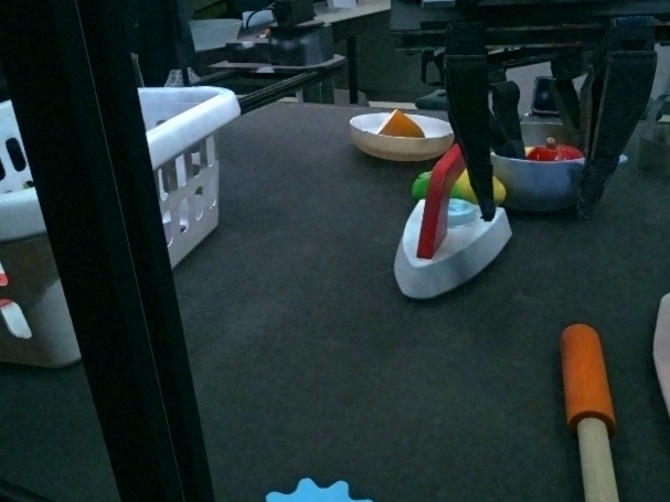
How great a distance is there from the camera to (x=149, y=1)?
1017mm

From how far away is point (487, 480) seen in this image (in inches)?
10.90

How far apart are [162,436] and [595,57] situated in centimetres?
27.8

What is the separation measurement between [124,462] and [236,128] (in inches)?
28.09

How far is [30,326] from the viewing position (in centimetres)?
34.7

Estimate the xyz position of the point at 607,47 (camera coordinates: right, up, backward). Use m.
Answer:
(0.127, 0.095, -0.296)

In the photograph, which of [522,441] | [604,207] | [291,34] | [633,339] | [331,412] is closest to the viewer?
[522,441]

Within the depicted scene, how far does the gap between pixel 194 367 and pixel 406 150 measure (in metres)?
0.365

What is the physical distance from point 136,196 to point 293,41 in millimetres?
1015

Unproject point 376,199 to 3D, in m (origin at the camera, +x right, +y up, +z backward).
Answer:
(0.039, 0.048, -0.588)

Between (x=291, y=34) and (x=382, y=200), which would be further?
(x=291, y=34)

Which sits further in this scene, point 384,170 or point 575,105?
point 384,170

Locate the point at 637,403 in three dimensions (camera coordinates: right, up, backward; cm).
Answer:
(15.0, -7.6, -31.6)

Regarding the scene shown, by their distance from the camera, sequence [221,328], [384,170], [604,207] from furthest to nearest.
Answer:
[384,170], [604,207], [221,328]

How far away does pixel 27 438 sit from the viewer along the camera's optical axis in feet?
1.040

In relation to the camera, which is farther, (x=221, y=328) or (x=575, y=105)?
(x=575, y=105)

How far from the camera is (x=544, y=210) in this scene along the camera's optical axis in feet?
1.724

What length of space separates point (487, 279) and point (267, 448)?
20.7cm

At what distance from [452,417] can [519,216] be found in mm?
263

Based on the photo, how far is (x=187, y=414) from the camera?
18.3 centimetres

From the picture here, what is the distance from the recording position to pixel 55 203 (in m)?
0.147

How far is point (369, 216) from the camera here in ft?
1.807

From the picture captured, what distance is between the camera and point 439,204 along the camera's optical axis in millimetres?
414
